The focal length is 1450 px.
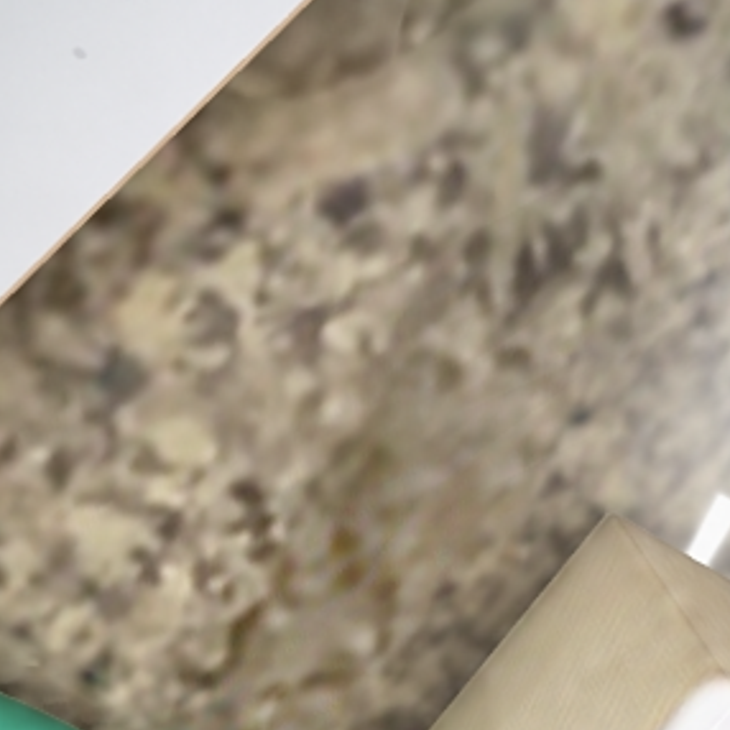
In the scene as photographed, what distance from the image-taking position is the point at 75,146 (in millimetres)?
191

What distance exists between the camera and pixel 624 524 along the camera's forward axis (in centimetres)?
25.2

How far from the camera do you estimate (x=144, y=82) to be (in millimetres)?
190

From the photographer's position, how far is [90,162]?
7.58 inches

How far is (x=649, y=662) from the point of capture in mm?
227

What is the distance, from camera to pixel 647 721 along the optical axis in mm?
221

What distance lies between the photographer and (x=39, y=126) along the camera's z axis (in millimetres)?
189
